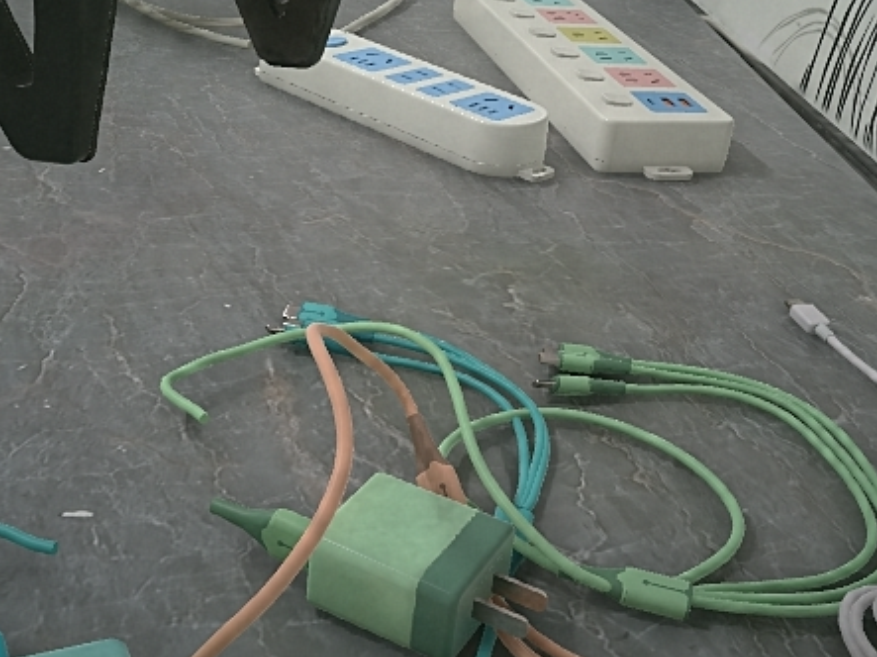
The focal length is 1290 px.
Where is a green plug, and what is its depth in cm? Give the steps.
Position in the image: (396, 576)
Edges: (398, 644), (461, 504)
Apparent size = sqrt((461 - 398)^2 + (644 - 504)^2) = 154 px
True size: about 4.3 cm
Distance from the camera = focal length * true size / apparent size = 1290 * 4.3 / 154 = 36.0 cm
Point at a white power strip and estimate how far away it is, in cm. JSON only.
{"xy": [610, 129], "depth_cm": 67.1}
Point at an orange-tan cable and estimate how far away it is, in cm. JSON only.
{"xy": [442, 477], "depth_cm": 37.9}
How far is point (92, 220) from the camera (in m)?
0.573
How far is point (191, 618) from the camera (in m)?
0.353
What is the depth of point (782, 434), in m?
0.469
